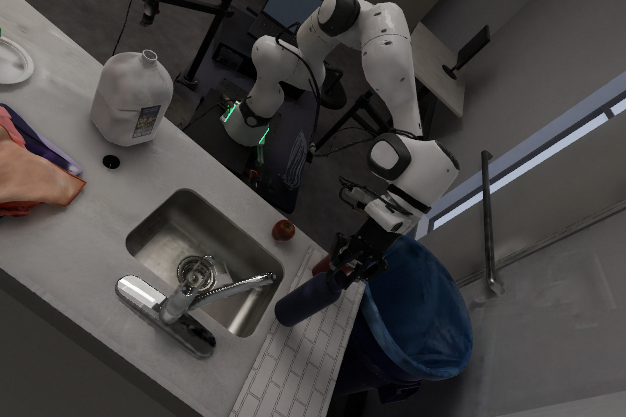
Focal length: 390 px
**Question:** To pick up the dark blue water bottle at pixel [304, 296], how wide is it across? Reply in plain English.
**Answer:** The real width of the dark blue water bottle at pixel [304, 296] is roughly 6.8 centimetres.

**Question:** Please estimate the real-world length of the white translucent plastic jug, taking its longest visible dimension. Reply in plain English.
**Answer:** The true length of the white translucent plastic jug, not its pixel size, is 25.0 centimetres.

